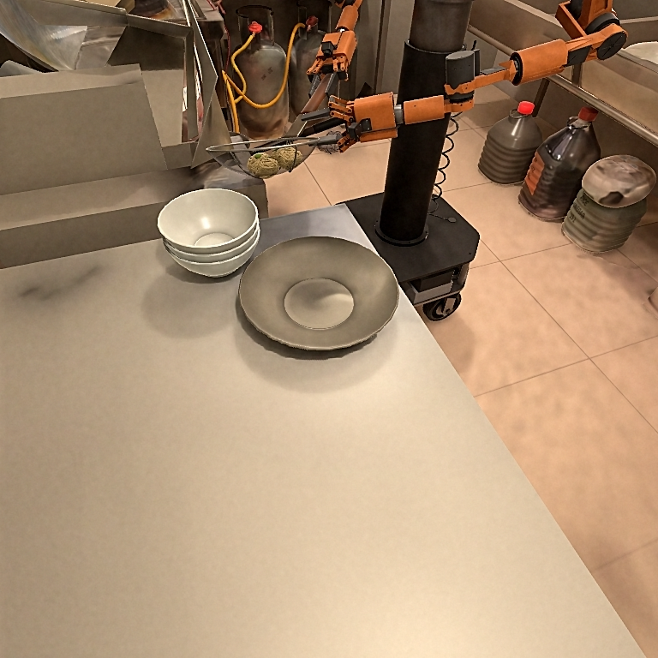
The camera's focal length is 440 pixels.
As for the red-capped jug at (510, 142) and the dish at (309, 283), the farther away is the red-capped jug.
The red-capped jug at (510, 142) and point (65, 415) are 242 cm apart.
The white bowl at (200, 228) and point (519, 179) differ in depth, and the closer of them is the white bowl at (200, 228).
Judging by eye, point (164, 375) is 67 cm from the camera.
Point (519, 168) appears at a camera distance of 241 cm.
